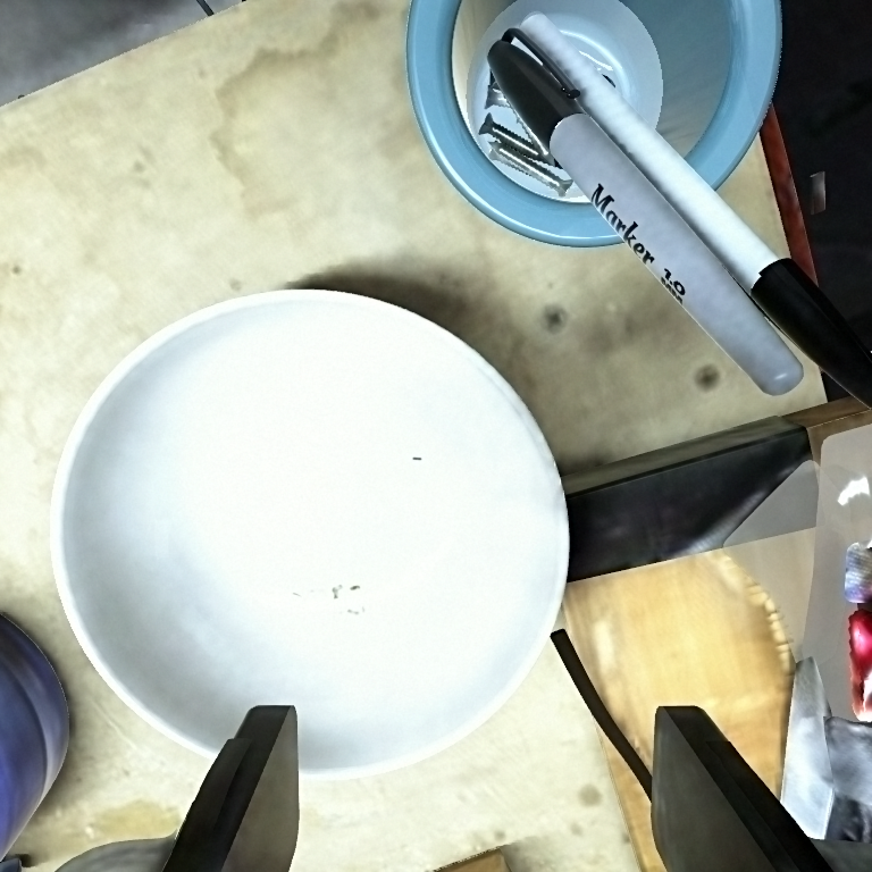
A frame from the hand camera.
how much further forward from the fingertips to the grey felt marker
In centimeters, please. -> Around 4.6 centimetres.
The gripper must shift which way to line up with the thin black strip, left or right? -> Right.
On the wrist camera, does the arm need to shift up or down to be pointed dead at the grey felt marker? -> Up.
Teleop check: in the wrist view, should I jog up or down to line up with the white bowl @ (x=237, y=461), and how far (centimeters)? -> 3.0 centimetres up.
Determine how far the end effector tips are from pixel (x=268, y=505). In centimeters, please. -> Around 14.3 centimetres.
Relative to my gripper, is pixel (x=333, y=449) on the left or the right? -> Left.
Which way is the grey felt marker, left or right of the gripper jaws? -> Right.
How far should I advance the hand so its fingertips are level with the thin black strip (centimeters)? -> Around 11.3 centimetres.
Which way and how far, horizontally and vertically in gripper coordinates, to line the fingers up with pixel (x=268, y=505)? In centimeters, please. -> 6.3 centimetres left, 1.4 centimetres up.
